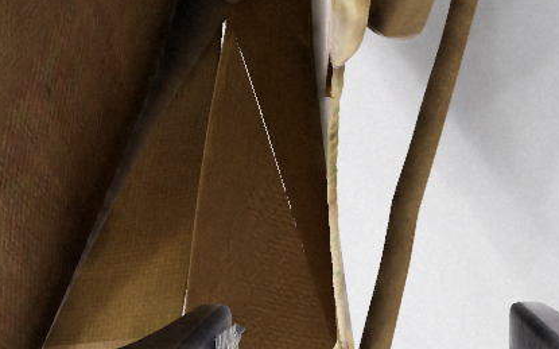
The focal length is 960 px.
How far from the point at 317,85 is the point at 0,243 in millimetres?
169

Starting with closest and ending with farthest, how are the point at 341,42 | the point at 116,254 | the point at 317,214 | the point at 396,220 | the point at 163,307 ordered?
the point at 341,42, the point at 396,220, the point at 163,307, the point at 116,254, the point at 317,214

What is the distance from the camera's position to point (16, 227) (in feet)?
1.198

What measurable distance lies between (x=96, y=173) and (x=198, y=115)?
0.189 feet

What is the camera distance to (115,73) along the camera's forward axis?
400mm

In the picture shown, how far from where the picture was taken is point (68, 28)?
0.351 meters

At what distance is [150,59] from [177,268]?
122 mm

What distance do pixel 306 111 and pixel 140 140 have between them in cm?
7.6

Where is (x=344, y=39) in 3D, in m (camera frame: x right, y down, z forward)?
(0.010, -0.021, 0.147)

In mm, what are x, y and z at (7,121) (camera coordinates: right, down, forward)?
(-93, -18, 339)

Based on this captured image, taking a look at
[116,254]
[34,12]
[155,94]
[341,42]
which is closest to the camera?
[341,42]

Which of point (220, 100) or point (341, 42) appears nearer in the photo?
point (341, 42)

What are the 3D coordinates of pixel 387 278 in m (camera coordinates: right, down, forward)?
(0.033, 0.032, 0.294)

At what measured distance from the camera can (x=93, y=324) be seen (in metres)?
0.371

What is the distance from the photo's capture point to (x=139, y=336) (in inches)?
14.01

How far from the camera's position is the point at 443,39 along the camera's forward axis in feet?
1.025

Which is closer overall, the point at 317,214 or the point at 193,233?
the point at 193,233

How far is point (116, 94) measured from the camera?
1.341 feet

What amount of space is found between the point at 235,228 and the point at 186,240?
19 millimetres

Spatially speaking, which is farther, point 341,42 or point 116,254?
point 116,254

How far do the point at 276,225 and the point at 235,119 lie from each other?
4.5 centimetres

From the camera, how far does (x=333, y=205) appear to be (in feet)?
0.656

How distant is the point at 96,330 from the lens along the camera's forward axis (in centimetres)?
36.9
